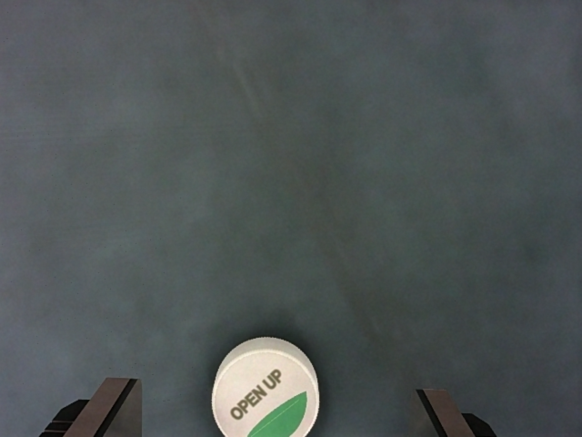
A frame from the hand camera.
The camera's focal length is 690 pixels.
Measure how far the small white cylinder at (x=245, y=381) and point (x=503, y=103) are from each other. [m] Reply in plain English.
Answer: A straight line from the small white cylinder at (x=245, y=381) to point (x=503, y=103) would be 0.111 m long.
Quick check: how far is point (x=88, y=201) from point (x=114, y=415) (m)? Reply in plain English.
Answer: The direct distance between point (x=88, y=201) and point (x=114, y=415) works out to 0.093 m.
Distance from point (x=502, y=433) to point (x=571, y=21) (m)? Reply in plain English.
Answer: Point (x=571, y=21) and point (x=502, y=433) are 0.125 m apart.
